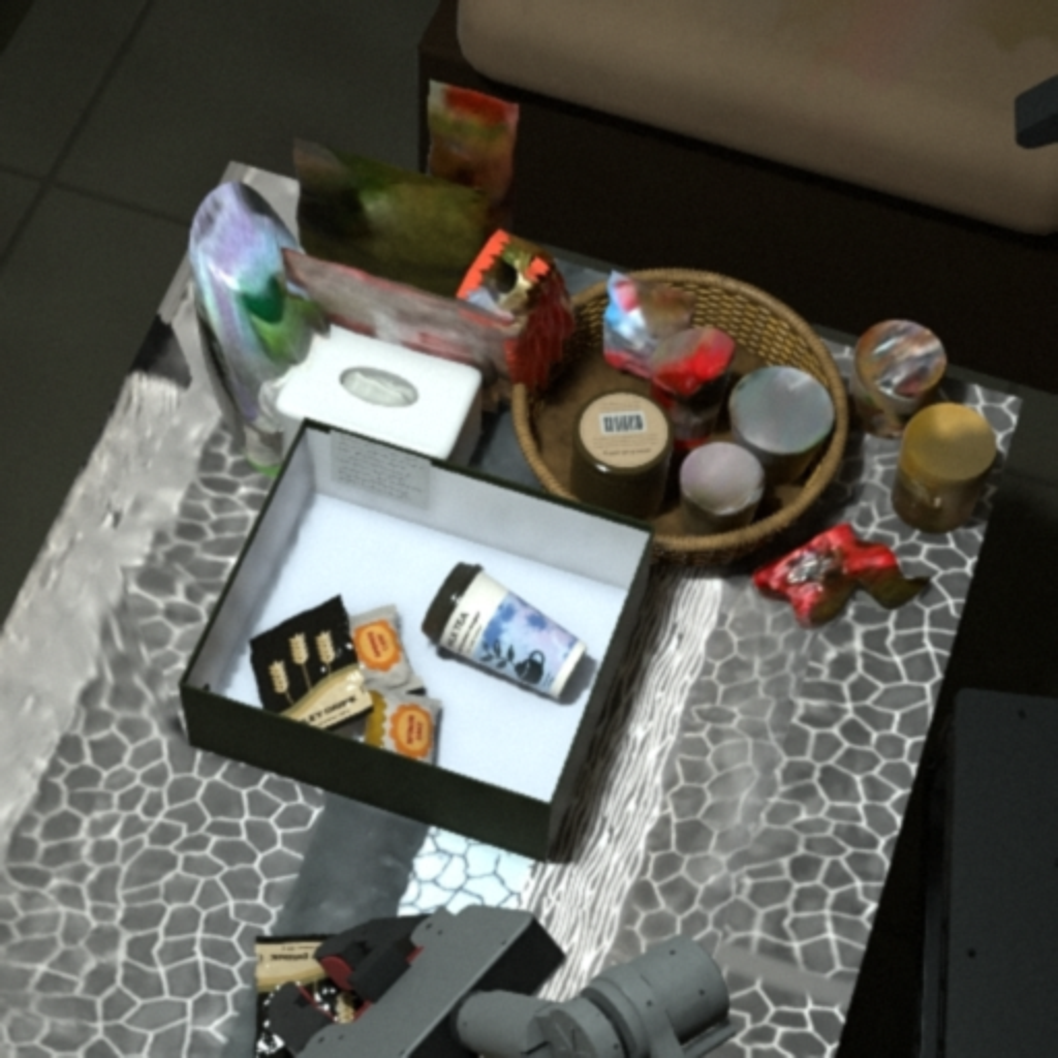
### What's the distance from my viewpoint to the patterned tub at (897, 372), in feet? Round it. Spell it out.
seven feet

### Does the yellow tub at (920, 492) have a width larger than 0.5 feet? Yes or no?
no

